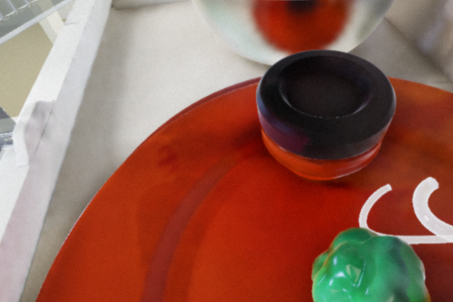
| the black lid at pixel (330, 103)_width | 6.2 cm. |
| depth of the black lid at pixel (330, 103) | 14.2 cm. |
